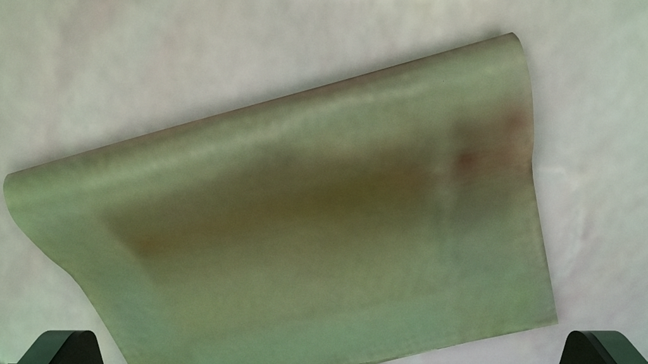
(1) Tool tip moves 30cm along its heading. Still short of the point at (417,157) afterwards? Answer in JSON.
Solution: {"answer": false}
(2) Tell me whether the jaws would still fall short of the point at (333,304) once pushed 34cm along their axis. Answer in JSON.
Solution: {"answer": false}
(3) What distance is the point at (64,231) from the robot's fingertips (cm)? Answer in JSON.
Solution: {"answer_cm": 23.8}
(4) On which side, left or right, of the fingers is the point at (417,157)? Answer in JSON.
Solution: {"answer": "right"}
(5) By how much, and which way, is the point at (333,304) off to the side of the gripper (cm)? Answer in JSON. Count right as positive.
Solution: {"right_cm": 0.6}
